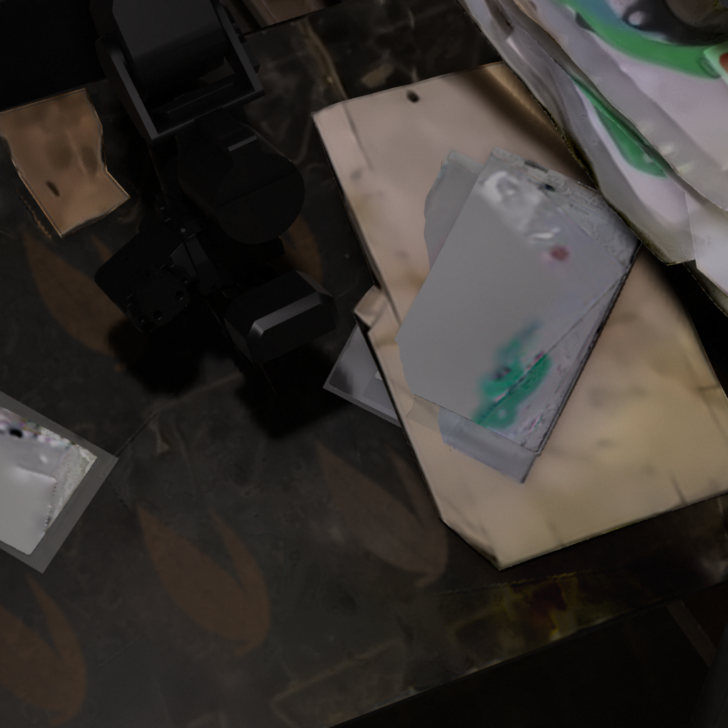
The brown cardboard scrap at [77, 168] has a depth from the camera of 5.8 ft.
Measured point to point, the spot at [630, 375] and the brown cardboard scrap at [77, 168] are 1.4 ft apart.
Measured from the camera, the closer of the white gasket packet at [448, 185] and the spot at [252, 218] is the spot at [252, 218].
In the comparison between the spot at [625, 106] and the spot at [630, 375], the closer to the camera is the spot at [625, 106].
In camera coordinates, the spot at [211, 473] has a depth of 5.6 ft.
